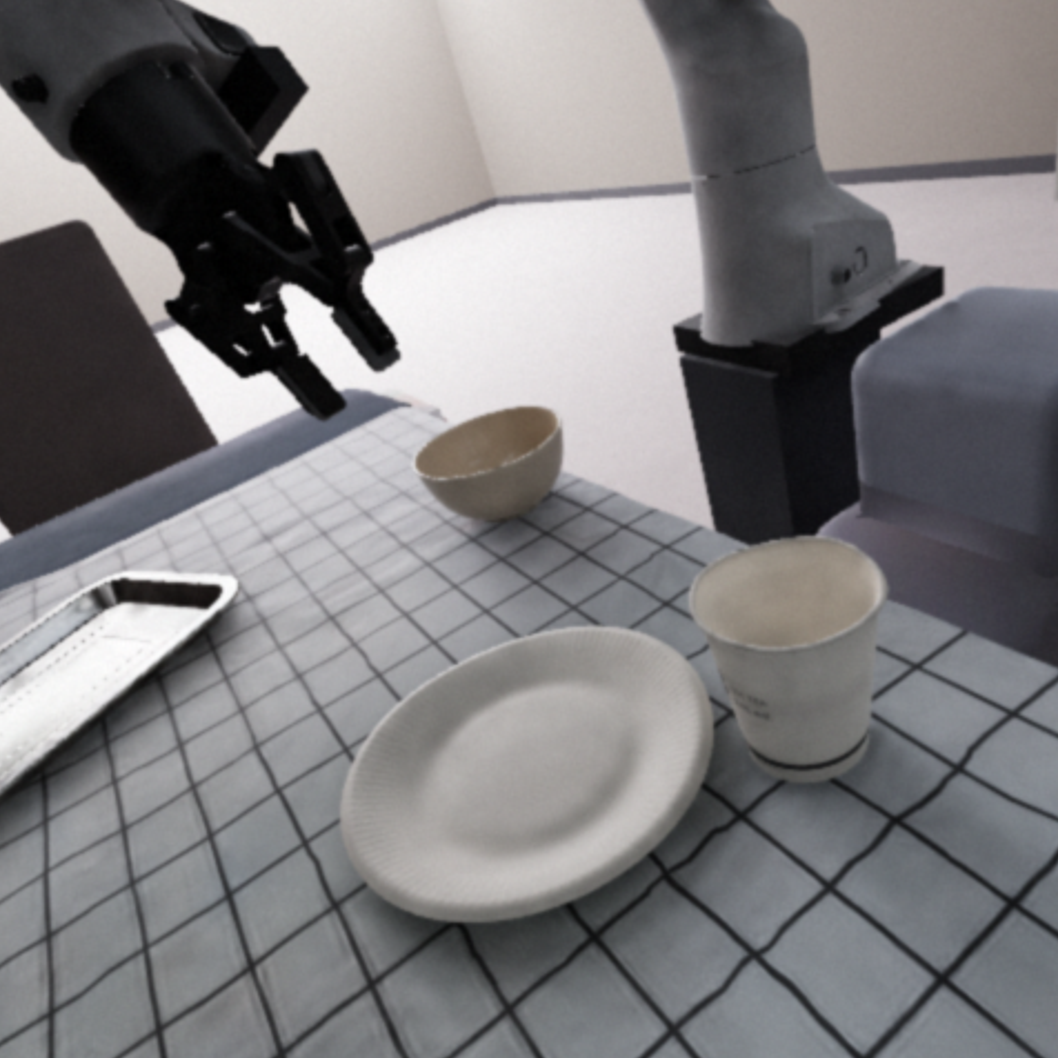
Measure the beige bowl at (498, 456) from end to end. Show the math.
True size ~ 10.5 cm
Opposite edges: (427, 490), (564, 445)
Size in pixels = sqrt((564 - 427)**2 + (490 - 445)**2) = 144 px
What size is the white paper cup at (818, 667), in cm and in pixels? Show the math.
True size ~ 9.8 cm
Opposite edges: (765, 542), (858, 759)
Size in pixels = sqrt((858 - 765)**2 + (759 - 542)**2) = 236 px
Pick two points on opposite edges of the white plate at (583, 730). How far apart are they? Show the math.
True size ~ 17.2 cm
Opposite edges: (353, 863), (704, 688)
Size in pixels = sqrt((704 - 353)**2 + (863 - 688)**2) = 392 px
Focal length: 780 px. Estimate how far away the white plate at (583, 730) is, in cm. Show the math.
Depth = focal length * true size / size in pixels = 780 * 17.2 / 392 = 34.2 cm
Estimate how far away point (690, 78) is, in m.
0.619
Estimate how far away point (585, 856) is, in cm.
31.2
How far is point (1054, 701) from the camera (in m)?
0.329
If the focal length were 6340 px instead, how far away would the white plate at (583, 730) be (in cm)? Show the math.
Depth = focal length * true size / size in pixels = 6340 * 17.2 / 392 = 278.2 cm
